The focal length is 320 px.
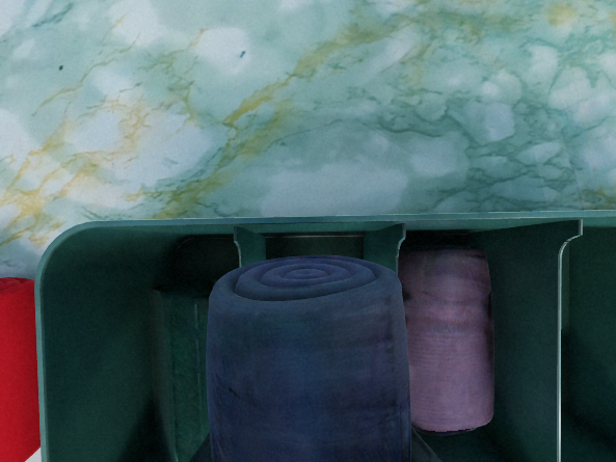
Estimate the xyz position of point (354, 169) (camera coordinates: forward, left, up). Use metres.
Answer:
(0.190, -0.027, 0.036)

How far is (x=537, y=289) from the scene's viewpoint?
13.2 centimetres

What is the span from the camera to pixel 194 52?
0.190 meters

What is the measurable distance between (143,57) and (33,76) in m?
0.068

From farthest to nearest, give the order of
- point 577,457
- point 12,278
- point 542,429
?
point 12,278
point 577,457
point 542,429

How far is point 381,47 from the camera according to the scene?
0.190m

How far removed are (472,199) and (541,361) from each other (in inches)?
3.65

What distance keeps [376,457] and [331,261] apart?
4.7 cm

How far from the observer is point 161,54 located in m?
0.190

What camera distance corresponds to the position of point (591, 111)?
0.190 m

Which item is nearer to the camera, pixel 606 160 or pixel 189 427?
pixel 189 427

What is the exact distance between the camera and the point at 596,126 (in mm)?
190

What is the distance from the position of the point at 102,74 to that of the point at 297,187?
0.134 m

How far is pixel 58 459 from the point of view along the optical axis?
108 millimetres

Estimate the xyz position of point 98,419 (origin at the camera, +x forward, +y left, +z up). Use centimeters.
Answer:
(12.6, 8.5, -7.6)

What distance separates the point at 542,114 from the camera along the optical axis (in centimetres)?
19.0

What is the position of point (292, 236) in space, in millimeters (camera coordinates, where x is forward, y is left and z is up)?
(187, 9, -3)

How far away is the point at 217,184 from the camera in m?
0.190

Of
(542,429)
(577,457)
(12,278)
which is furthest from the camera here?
(12,278)

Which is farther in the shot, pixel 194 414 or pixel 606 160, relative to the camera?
pixel 606 160

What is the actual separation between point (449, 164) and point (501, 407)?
0.128 metres

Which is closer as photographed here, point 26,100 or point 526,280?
point 526,280

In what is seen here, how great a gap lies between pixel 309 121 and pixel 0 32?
0.631ft
